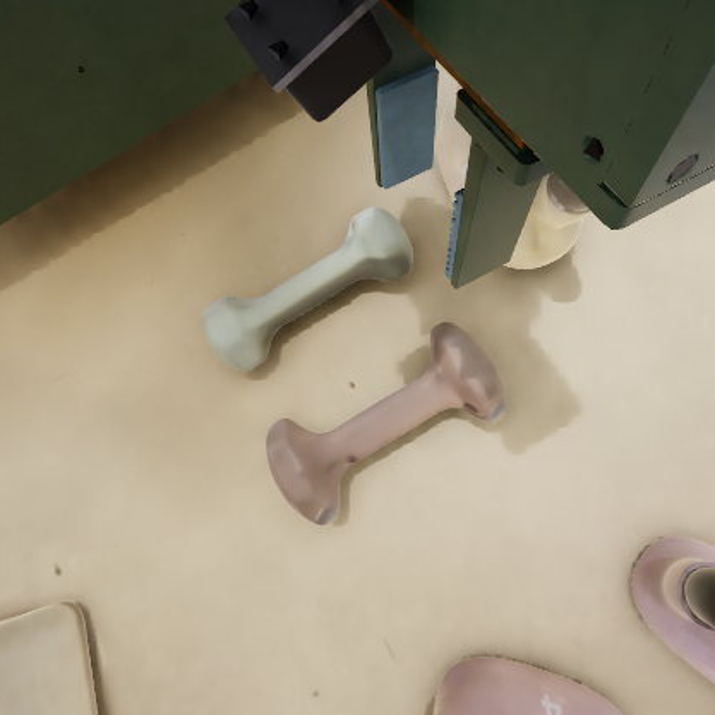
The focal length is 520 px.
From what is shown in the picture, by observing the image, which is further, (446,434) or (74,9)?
(446,434)

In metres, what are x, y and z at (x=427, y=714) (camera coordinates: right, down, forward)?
(0.047, 0.233, 0.356)

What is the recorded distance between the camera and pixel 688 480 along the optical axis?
0.353 meters

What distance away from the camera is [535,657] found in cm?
35.1

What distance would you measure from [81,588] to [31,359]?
183mm

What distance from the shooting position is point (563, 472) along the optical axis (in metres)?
0.366

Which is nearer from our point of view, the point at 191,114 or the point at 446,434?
the point at 446,434

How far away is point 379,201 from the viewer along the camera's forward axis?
1.363 ft

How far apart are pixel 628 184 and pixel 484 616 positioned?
0.350m

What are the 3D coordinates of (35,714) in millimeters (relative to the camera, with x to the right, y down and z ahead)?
(-188, 209, 327)

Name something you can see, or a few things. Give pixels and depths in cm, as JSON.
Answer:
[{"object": "pinkish brown dumbbell", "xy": [463, 383], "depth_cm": 32.0}, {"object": "pink kettlebell", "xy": [690, 595], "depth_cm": 24.1}, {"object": "pale dumbbell", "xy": [251, 330], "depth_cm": 36.5}]

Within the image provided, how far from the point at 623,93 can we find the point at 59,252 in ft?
1.577

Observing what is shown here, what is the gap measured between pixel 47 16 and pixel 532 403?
0.382 meters

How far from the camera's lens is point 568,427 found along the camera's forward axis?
36.9 centimetres

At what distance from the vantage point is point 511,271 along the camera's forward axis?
392mm

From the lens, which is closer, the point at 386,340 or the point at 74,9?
the point at 74,9

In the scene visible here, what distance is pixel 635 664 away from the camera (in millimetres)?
342

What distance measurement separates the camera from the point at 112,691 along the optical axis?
38.7 centimetres
